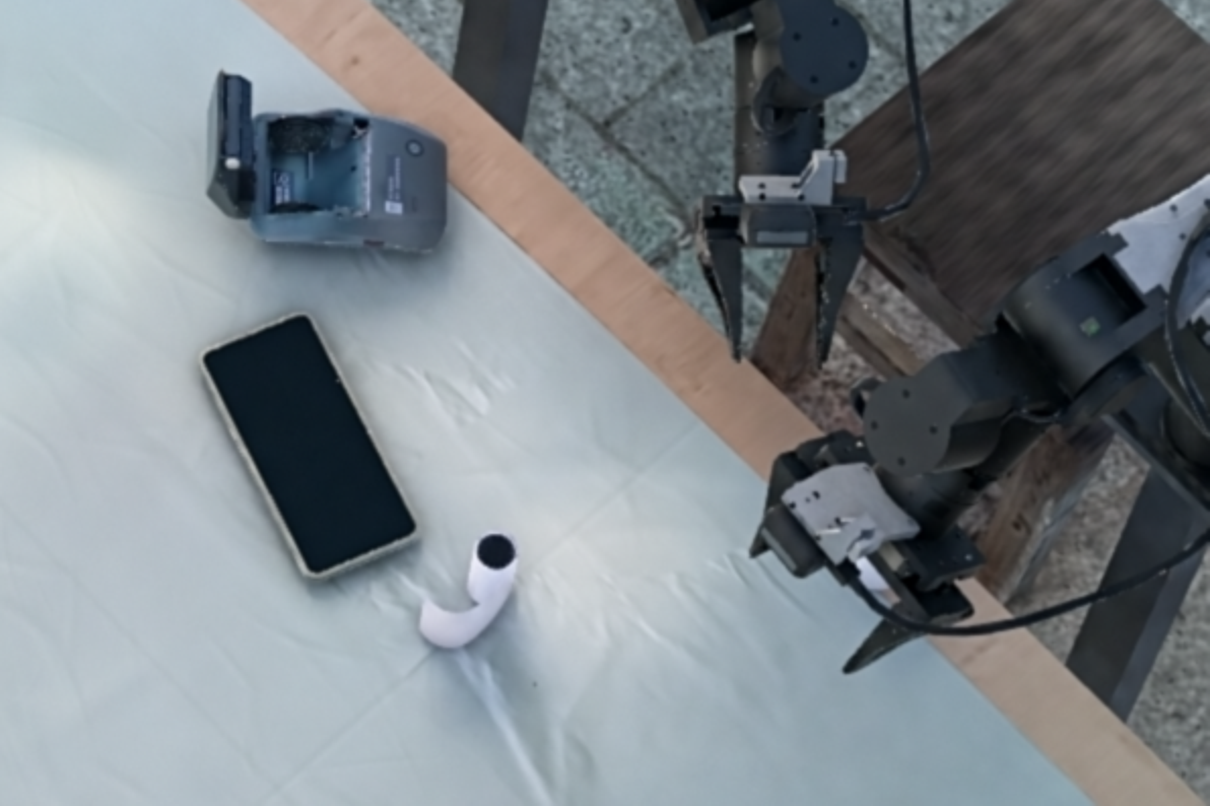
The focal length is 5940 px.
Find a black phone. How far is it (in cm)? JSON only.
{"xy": [269, 403], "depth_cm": 372.1}
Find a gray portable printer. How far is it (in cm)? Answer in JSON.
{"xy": [390, 169], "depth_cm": 376.4}
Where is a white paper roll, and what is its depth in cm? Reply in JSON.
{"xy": [484, 585], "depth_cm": 364.9}
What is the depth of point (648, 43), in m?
4.445
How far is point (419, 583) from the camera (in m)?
3.681
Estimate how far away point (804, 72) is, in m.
3.608
